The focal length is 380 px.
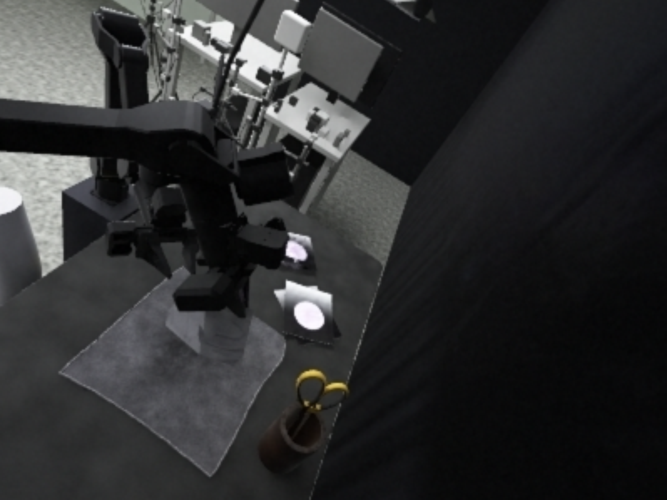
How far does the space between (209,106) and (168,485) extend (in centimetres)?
108.1

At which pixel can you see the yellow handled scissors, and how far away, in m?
(320,393), 0.585 m

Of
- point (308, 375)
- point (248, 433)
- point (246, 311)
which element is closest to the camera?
point (246, 311)

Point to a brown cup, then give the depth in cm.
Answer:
[280,447], 58.2 cm

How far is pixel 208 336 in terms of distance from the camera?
0.560 meters

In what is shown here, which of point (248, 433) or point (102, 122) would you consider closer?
point (102, 122)

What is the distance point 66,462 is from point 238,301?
13.78 inches

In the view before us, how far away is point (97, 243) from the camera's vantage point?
2.574ft

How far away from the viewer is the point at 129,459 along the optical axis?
546mm

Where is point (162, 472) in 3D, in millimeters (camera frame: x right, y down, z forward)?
(-270, 347, 555)

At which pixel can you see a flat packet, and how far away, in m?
(316, 316), 0.919 m

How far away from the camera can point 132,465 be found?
1.780 feet

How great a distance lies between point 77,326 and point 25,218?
0.345 metres

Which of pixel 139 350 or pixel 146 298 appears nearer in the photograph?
pixel 139 350

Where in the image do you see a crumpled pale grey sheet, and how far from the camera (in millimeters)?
(229, 338), 554 millimeters

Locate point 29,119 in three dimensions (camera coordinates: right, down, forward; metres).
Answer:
(-0.279, -0.117, 0.335)

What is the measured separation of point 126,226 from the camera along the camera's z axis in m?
0.565

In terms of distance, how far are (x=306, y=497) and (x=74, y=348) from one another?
47.5 cm

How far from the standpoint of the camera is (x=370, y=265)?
118.8 centimetres

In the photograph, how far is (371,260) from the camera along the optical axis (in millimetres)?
1210

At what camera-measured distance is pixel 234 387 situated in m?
0.704
